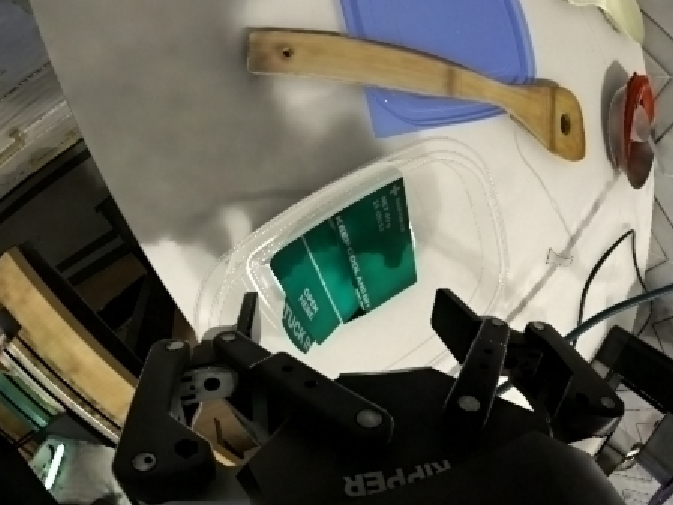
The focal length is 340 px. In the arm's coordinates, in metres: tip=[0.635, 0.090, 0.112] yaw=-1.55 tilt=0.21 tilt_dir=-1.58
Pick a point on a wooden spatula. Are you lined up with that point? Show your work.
Wooden spatula: at (309, 53)
Going straight down, the gripper lands at: (334, 283)
Offset right in the image ≈ -0.014 m
Offset up in the image ≈ 0.121 m
Image right, in the arm's axes = (cos(yaw), sin(yaw)) = (cos(-1.55), sin(-1.55)) = (0.021, -1.000)
Image up, in the arm's axes = (-sin(yaw), cos(yaw)) = (1.000, 0.021)
Move = offset right · image right + offset up · image up = -0.014 · (0.021, -1.000) + 0.121 · (1.000, 0.021) = (0.121, 0.017) m
Target = tip + move = (0.635, 0.090) + (0.121, 0.017) = (0.756, 0.107) m
Length of the move = √(0.121² + 0.017²) = 0.122 m
Lined up (within 0.02 m)? 0.122 ≥ 0.02, so no
